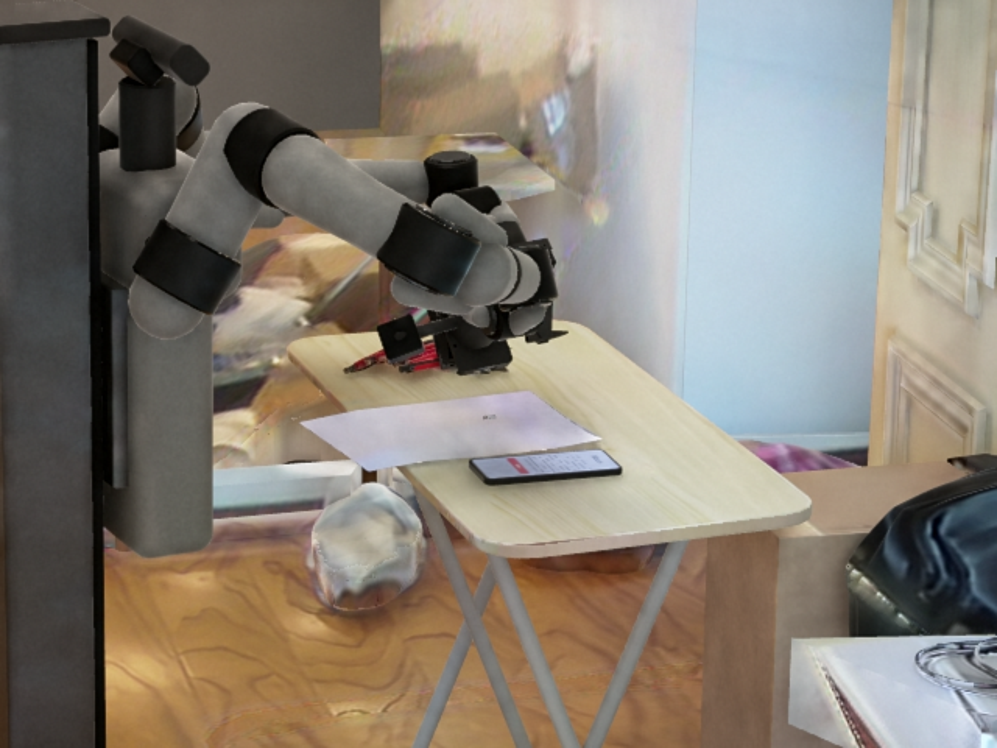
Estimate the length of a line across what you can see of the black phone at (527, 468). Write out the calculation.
Real size ≈ 16.3 cm
Edge pixels: (473, 473), (616, 461)
Size in the image = √((616 - 473)² + (473 - 461)²) = 144 px
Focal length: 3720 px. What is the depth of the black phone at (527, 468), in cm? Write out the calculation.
Distance from the camera = focal length × real size / size in the image = 3720 × 16.3 / 144 = 421.1 cm
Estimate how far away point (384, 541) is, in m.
5.669
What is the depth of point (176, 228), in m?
3.767
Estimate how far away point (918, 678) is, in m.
3.852
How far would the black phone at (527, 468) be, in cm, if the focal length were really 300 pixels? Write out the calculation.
Distance from the camera = focal length × real size / size in the image = 300 × 16.3 / 144 = 34.0 cm
